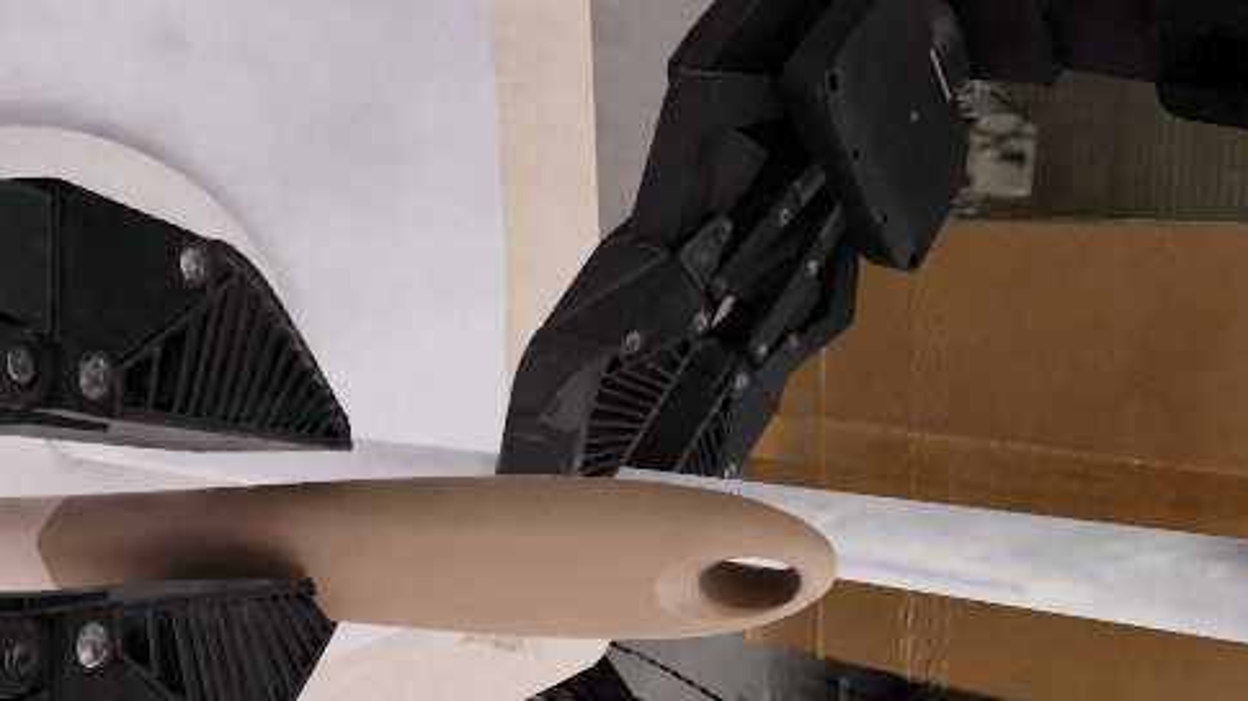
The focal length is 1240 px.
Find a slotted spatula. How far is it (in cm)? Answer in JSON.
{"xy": [349, 545], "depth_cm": 17.6}
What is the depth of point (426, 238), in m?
0.585
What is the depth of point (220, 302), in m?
0.157
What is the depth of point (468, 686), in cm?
66.9
